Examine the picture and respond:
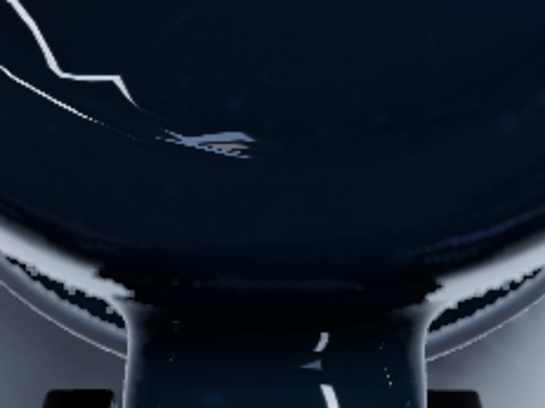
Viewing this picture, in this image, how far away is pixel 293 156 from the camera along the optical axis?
0.16m

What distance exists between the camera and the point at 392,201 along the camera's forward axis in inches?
6.26

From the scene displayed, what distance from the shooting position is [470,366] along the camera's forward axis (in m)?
0.25

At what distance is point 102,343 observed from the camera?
0.798 feet

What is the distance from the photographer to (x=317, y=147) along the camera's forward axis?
160mm

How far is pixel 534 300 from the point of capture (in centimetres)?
24.4

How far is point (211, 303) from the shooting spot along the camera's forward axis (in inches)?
6.45
